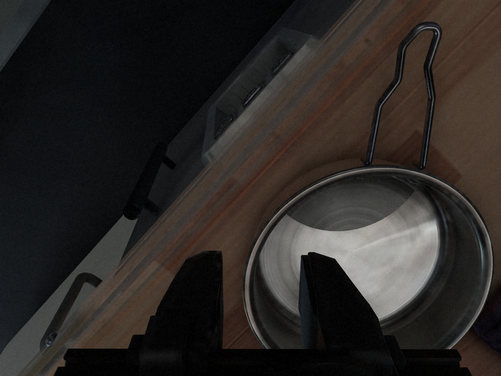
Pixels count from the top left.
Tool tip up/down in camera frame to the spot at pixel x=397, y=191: Up.
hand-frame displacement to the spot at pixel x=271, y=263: Right by 0.5 centimeters, down by 2.3 centimeters, forward by 4.7 centimeters.
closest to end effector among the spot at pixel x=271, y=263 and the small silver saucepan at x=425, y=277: The spot at pixel x=271, y=263.
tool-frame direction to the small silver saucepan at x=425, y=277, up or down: Down.
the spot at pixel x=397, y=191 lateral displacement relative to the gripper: Right by 5.8 centimeters.
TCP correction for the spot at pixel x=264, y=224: Right by 0.1 centimeters, up by 1.0 centimeters.
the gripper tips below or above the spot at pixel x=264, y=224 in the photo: Below.
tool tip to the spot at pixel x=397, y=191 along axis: 5.0 centimeters.
